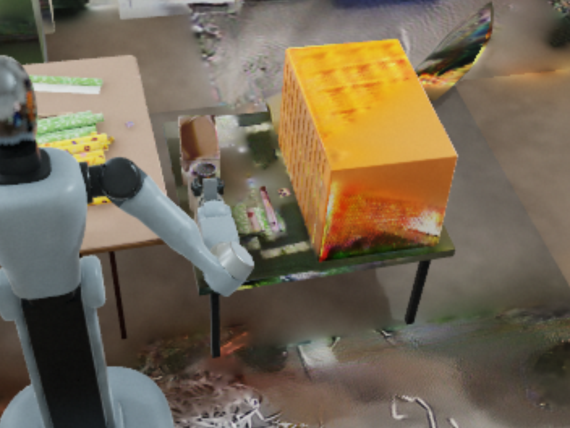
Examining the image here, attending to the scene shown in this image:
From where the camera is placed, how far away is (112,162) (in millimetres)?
2047

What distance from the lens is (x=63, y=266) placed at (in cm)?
211.9

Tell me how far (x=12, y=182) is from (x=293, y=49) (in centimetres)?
138.1

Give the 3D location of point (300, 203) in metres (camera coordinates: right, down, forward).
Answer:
(0.056, -0.038, 3.087)

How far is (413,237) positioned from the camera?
9.696 feet

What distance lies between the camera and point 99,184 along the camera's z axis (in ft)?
6.73

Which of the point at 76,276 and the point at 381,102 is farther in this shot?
the point at 381,102

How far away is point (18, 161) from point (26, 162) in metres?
0.02

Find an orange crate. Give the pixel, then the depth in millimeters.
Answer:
(353, 114), 2827 millimeters

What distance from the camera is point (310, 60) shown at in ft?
9.89

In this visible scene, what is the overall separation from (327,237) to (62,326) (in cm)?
94.2

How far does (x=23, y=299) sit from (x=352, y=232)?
1098 mm

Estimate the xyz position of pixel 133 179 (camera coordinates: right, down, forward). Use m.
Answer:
(-0.361, -0.083, 2.054)

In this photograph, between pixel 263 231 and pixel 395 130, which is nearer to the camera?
pixel 395 130

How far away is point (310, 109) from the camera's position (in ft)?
9.30

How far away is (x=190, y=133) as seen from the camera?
124.24 inches

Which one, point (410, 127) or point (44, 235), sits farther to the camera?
point (410, 127)

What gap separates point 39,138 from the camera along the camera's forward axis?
9.380ft
